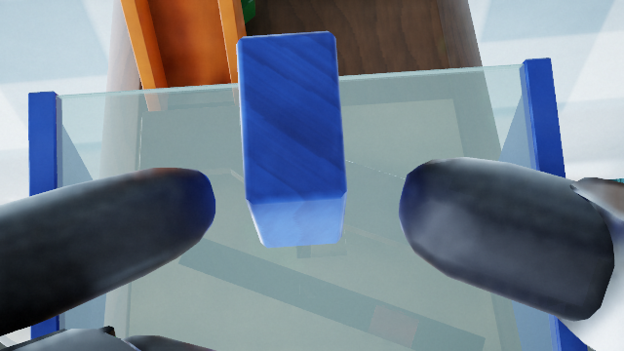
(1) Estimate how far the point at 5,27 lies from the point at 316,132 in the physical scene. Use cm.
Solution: 25.0 centimeters
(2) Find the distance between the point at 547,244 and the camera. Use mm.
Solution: Somewhere near 83 millimeters.
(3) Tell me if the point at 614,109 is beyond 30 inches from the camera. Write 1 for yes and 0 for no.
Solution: 0
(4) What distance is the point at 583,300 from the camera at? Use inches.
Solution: Maybe 3.2 inches.
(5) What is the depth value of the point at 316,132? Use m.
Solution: Roughly 0.094 meters.
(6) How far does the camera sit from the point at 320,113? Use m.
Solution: The camera is 0.094 meters from the point at 320,113.
